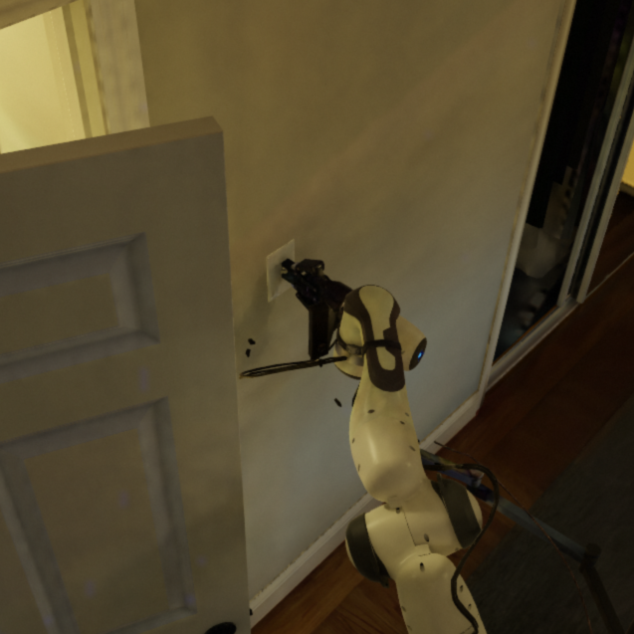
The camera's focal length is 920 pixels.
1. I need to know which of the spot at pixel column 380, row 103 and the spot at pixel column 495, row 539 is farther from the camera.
the spot at pixel column 495, row 539
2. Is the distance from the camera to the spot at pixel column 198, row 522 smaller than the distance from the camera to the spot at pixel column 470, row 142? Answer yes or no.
yes
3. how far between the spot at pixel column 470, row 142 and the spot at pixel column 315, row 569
1.44 m
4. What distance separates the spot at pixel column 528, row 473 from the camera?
3.19 m
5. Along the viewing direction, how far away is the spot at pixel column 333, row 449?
2.59 m
